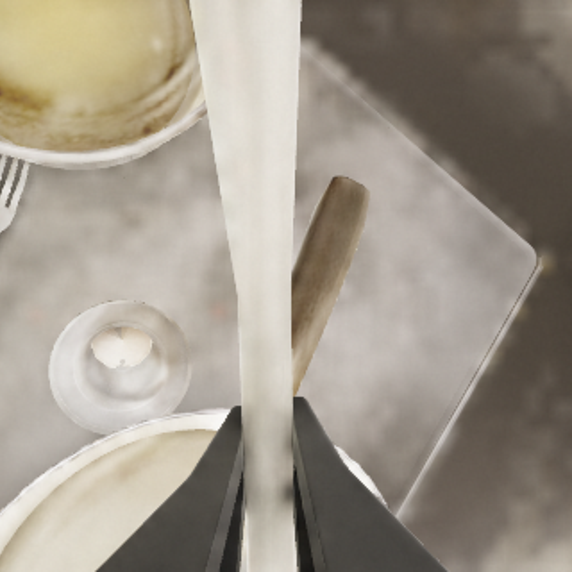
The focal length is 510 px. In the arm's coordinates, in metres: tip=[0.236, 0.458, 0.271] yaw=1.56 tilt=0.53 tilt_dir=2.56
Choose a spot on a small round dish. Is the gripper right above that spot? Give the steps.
Small round dish: pixel (95, 392)
Going straight down, the gripper lands at: (168, 303)
Gap right in the image ~ -0.050 m
Gap up in the image ~ -0.064 m
Image right, in the arm's axes = (cos(yaw), sin(yaw)) = (cos(1.56), sin(1.56)) = (0.011, 1.000)
Image up, in the arm's axes = (-sin(yaw), cos(yaw)) = (-1.000, 0.011)
Move = gap right * image right + gap up * image up = -0.050 * (0.011, 1.000) + (-0.064) * (-1.000, 0.011) = (0.063, -0.051) m
Target = tip + move = (0.236, 0.458) + (0.063, -0.051) = (0.299, 0.407) m
Length of the move = sqrt(0.063**2 + (-0.051)**2) = 0.081 m
Lined up (within 0.02 m)? 0.081 >= 0.02, so no
